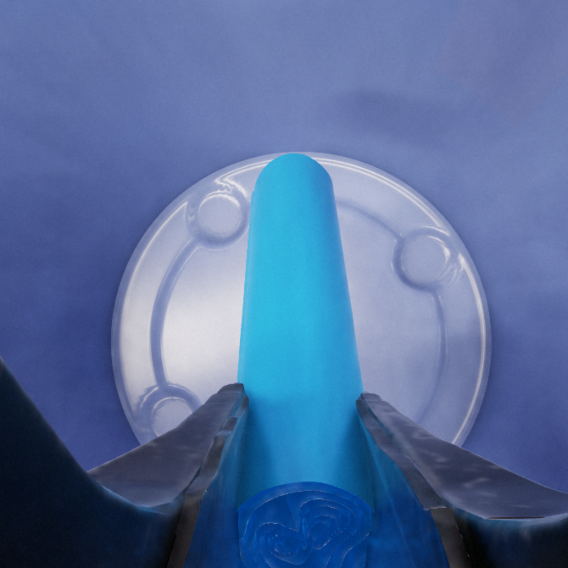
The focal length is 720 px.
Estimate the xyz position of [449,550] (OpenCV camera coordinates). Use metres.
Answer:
(0.015, 0.024, 0.064)

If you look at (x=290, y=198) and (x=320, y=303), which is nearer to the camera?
(x=320, y=303)

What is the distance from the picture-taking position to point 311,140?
1.122 feet

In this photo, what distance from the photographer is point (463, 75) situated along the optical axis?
0.233 m

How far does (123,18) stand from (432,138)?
133 mm

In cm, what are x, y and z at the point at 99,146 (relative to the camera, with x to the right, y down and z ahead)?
(-7.1, -5.3, 27.6)

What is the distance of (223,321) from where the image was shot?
35.0 centimetres

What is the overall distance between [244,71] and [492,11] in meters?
0.105

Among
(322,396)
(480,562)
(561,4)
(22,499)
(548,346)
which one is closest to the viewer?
(22,499)

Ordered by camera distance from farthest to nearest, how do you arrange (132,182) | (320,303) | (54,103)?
(132,182) > (54,103) > (320,303)

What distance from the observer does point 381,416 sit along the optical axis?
0.370ft

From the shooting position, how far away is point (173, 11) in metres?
0.223

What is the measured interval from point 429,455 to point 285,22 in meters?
0.184

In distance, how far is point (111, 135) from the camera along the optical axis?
0.905ft

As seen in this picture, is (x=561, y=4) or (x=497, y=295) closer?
(x=561, y=4)

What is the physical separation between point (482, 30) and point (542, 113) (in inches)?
1.30

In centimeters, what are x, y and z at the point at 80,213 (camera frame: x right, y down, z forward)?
(-8.5, -3.0, 29.9)

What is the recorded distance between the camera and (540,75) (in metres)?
0.205

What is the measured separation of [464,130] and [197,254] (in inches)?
5.75

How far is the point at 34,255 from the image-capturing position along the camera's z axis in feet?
0.921

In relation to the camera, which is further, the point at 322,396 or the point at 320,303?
the point at 320,303

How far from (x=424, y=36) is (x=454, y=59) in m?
0.013

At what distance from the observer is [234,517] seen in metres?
0.104
